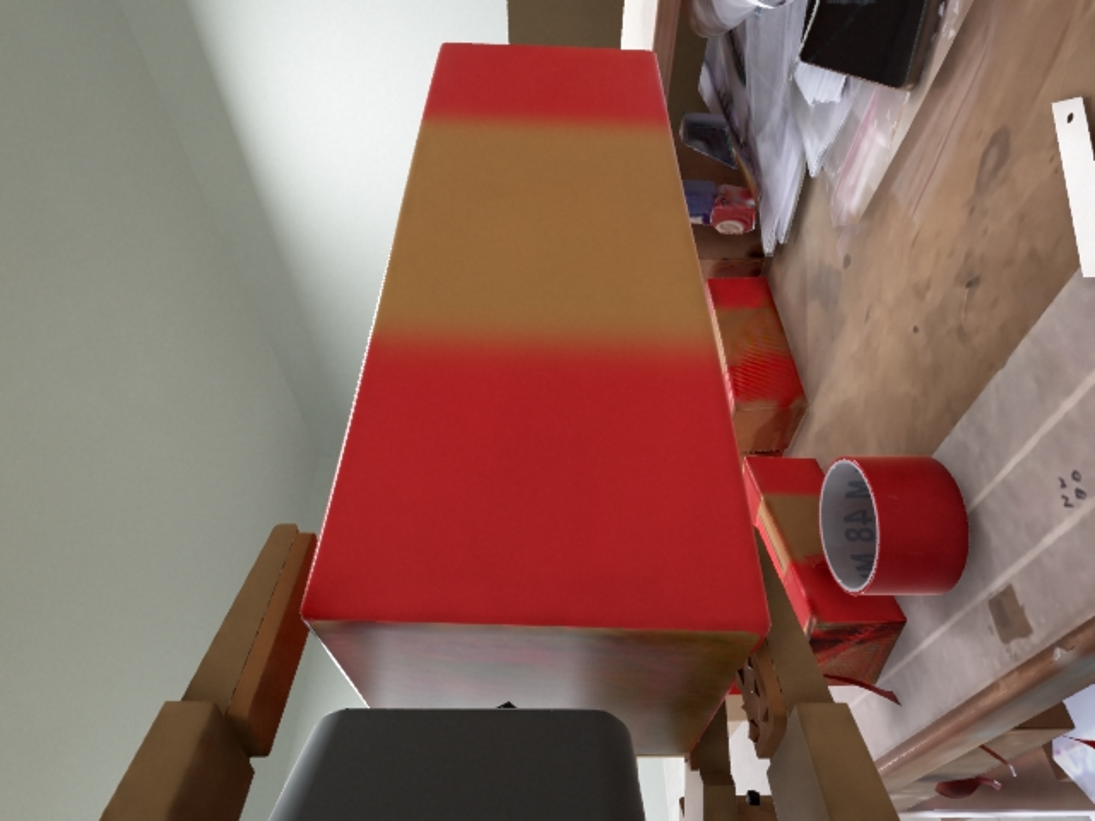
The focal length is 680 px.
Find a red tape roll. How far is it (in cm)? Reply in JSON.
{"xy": [919, 541], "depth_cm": 39.9}
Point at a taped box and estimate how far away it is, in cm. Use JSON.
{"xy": [481, 399], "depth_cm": 12.0}
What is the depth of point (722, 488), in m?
0.11
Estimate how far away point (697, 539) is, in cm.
10.3
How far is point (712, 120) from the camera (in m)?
0.70
